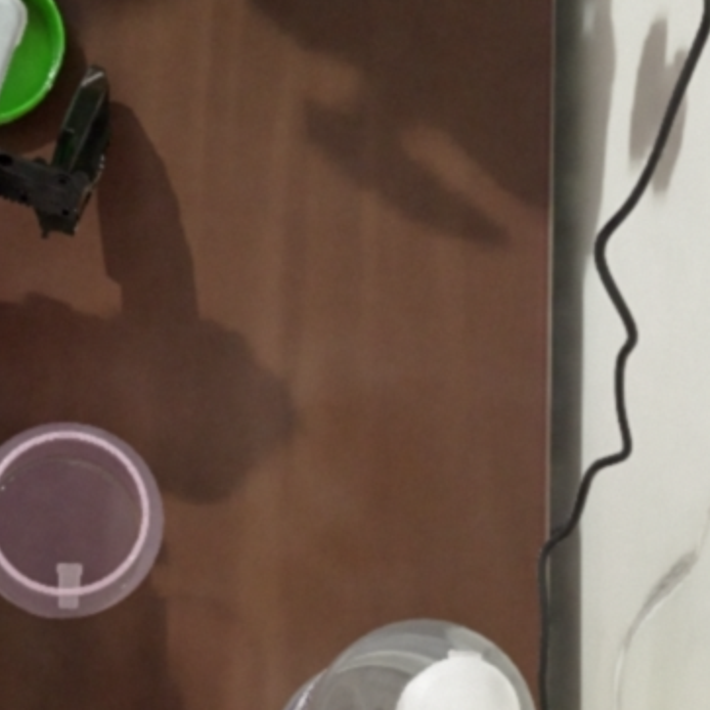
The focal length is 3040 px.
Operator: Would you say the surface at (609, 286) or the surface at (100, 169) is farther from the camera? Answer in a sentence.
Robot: Seen from the camera, of the surface at (609, 286) and the surface at (100, 169) the further one is the surface at (100, 169).
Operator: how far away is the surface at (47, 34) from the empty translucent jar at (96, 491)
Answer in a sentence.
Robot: The empty translucent jar at (96, 491) and the surface at (47, 34) sit about 6.4 inches from each other.
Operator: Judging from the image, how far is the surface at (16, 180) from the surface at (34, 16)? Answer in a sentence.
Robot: The 3D distance between the surface at (16, 180) and the surface at (34, 16) comes to 4.3 inches.
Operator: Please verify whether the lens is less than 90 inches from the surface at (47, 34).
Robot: yes
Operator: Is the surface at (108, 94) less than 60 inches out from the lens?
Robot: yes
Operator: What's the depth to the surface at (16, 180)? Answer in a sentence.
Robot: Along the camera's viewing axis, the surface at (16, 180) is 38.5 inches out.
